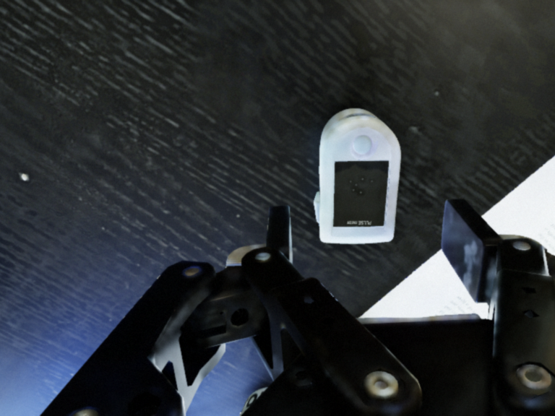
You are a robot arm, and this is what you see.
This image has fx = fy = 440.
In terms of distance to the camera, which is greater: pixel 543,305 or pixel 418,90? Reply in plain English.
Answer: Looks like pixel 418,90.
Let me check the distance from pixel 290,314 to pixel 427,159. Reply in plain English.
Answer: Straight line: 16.4 cm.
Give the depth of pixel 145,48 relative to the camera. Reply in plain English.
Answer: Looks like 21.1 cm.
